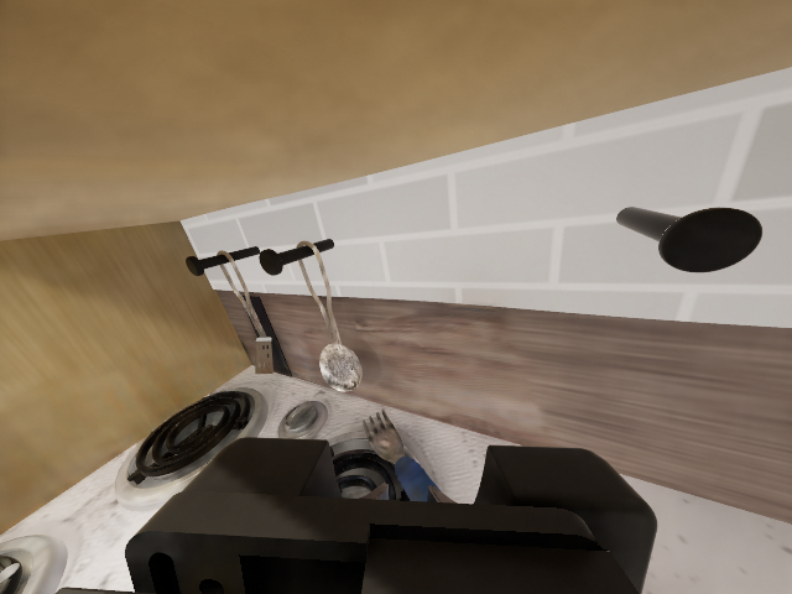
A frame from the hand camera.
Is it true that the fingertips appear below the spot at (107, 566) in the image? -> No.
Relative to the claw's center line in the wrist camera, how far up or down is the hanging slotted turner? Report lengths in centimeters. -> Up 3.3 centimeters.
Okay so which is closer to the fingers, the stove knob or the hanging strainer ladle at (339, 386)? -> The hanging strainer ladle.
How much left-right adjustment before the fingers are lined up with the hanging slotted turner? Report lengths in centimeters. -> Left 16.4 centimeters.
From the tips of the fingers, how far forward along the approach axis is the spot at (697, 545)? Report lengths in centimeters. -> 1.0 centimeters.
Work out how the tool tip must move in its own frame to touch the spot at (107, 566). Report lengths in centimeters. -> Left 21.8 centimeters, then down 9.5 centimeters, then forward 1.3 centimeters.
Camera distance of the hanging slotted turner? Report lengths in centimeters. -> 26.2 centimeters.
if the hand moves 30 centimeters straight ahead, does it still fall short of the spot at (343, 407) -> No.
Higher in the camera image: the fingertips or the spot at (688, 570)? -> The fingertips.
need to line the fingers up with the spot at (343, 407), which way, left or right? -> Left.
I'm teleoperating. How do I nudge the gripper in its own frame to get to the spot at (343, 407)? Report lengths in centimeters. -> Left 7.5 centimeters, then down 4.8 centimeters, then forward 13.4 centimeters.
